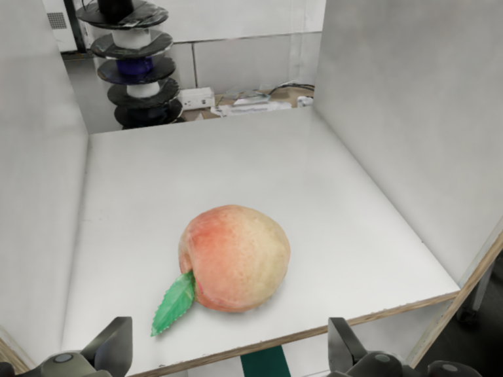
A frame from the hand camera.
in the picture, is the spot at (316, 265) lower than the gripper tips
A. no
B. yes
A
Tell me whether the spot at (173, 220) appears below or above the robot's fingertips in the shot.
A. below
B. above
B
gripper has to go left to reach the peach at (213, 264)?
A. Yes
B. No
A
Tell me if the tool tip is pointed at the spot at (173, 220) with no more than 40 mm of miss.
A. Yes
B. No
B
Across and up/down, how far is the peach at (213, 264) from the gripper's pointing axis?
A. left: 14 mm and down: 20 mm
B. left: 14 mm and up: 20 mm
B
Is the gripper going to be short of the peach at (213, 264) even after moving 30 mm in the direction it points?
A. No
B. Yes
B
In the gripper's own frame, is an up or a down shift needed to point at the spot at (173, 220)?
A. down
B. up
B
